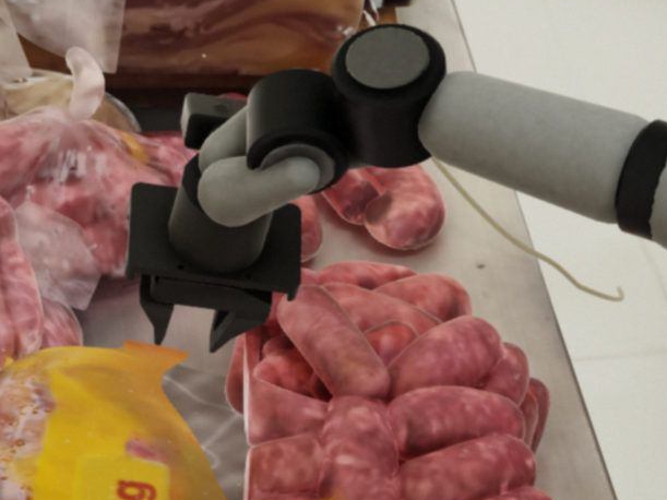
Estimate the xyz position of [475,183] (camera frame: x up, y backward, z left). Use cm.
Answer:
(4.7, -239.6, -10.1)

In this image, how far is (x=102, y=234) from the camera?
2259 mm

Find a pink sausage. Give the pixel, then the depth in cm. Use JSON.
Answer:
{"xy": [338, 346], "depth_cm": 208.7}

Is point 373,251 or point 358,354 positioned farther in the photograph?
point 373,251

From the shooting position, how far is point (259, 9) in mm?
2386

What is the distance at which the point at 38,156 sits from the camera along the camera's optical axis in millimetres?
2234

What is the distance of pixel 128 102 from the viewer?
2.429 metres

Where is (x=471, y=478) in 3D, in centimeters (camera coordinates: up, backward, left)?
(-13.7, -202.4, -8.3)

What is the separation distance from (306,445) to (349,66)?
11.40 inches

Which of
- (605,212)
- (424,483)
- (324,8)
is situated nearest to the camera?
(605,212)

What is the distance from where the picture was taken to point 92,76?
87.59 inches

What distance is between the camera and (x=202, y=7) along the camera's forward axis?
7.810 feet

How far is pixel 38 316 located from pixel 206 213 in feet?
0.786

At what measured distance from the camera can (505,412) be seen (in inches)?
81.49

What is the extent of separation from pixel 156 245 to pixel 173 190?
1.75 inches

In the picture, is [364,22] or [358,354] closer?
[358,354]

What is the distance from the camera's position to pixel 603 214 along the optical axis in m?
1.816

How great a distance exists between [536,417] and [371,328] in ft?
0.396
